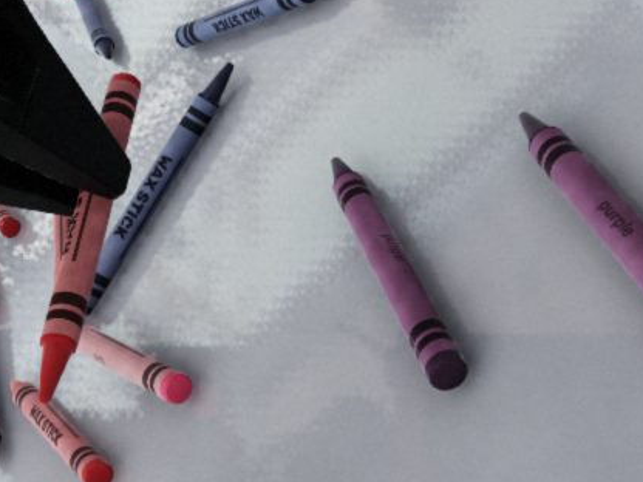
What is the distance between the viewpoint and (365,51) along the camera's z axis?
358 millimetres

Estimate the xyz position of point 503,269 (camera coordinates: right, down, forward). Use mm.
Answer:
(37, 6, 265)

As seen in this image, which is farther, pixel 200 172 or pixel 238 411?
pixel 200 172

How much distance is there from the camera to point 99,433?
0.376m

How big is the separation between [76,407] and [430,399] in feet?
0.541

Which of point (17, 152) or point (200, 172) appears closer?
point (17, 152)

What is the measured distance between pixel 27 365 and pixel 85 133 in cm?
16.2

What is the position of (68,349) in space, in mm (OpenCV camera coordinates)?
(-55, 24, 287)

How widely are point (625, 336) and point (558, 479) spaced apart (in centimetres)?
2.8

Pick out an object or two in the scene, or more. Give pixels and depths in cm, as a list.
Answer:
- red crayon (78, 275): 29.5 cm

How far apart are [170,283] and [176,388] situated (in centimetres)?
5.3

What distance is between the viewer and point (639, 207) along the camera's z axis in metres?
0.241

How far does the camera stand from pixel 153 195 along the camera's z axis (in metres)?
0.415

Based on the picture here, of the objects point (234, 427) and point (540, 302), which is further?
point (234, 427)

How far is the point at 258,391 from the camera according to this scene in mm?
318

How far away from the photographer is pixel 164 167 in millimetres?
414

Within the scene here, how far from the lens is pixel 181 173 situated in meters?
0.418

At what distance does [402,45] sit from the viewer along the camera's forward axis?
34.3 cm
